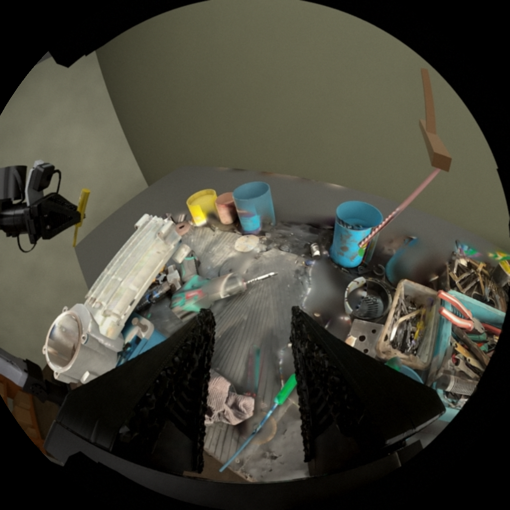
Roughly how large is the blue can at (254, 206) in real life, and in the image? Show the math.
Real size ≈ 16.0 cm
Edge pixels: (248, 182), (261, 234)
Size in pixels = √((261 − 248)² + (234 − 182)²) = 54 px
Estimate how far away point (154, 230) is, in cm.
25.3
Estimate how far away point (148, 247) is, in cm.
24.0
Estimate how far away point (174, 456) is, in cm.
3.5
